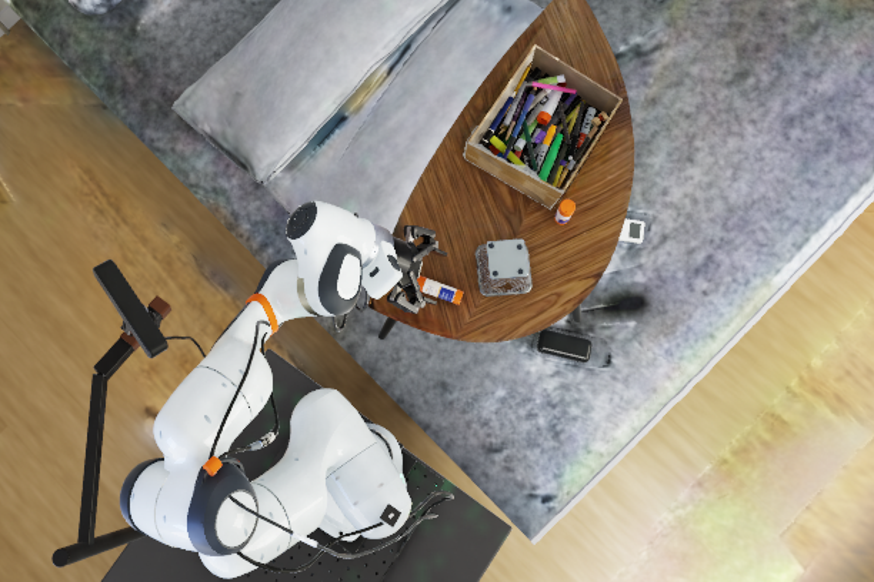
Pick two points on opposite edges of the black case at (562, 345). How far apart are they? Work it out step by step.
Real size ≈ 12.6 cm
Edge pixels: (537, 339), (590, 352)
Size in the image = √((590 − 537)² + (352 − 339)²) = 55 px
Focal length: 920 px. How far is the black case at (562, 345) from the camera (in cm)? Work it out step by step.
Distance = focal length × real size / size in the image = 920 × 12.6 / 55 = 210.8 cm
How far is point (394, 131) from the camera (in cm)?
220.8
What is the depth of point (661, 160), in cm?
229.3
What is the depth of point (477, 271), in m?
1.738
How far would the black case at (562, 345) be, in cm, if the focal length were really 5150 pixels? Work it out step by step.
Distance = focal length × real size / size in the image = 5150 × 12.6 / 55 = 1179.8 cm
